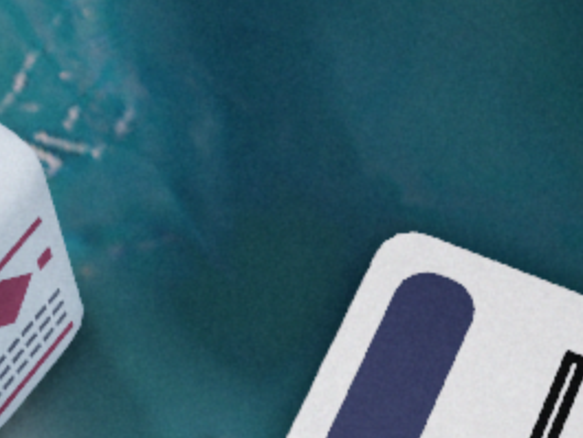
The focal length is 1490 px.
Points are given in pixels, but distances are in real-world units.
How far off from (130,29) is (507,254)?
0.442ft

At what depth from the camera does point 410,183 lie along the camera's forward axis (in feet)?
1.435

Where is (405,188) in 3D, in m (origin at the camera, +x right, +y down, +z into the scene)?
(0.033, -0.009, 0.437)

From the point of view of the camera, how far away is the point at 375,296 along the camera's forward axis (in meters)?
0.411

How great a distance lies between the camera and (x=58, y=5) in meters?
0.467

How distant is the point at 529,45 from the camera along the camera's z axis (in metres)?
0.460

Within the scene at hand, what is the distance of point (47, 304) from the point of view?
379 mm

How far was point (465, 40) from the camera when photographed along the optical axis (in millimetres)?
461

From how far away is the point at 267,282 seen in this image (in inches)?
16.62

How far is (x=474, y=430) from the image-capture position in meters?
0.393

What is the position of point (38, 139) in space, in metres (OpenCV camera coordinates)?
(-0.076, -0.024, 0.444)

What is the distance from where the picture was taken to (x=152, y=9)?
0.466 metres

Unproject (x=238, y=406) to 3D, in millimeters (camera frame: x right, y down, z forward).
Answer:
(-14, 51, 404)
